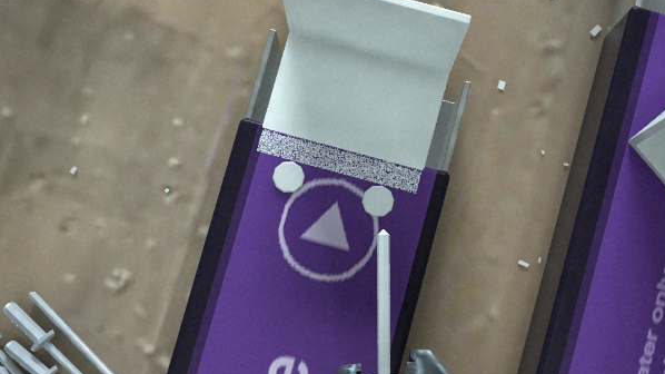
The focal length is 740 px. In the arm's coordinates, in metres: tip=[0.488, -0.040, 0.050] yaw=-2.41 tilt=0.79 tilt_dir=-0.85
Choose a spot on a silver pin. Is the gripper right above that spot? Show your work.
Silver pin: pixel (72, 335)
Where the gripper would land: (374, 353)
Offset right in the picture ≈ -0.081 m
Offset up in the picture ≈ 0.004 m
Picture right, in the arm's axes = (cos(yaw), sin(yaw)) = (cos(-2.41), sin(-2.41)) = (-0.744, -0.668)
Picture up, in the arm's axes = (-sin(yaw), cos(yaw)) = (0.668, -0.744)
Move = offset right × picture right + offset up × picture up = -0.081 × (-0.744, -0.668) + 0.004 × (0.668, -0.744) = (0.063, 0.051) m
New position = tip + move = (0.488, -0.040) + (0.063, 0.051) = (0.551, 0.011) m
Distance to move = √(0.063² + 0.051²) = 0.081 m
Lined up (within 0.02 m)? 0.081 ≥ 0.02, so no
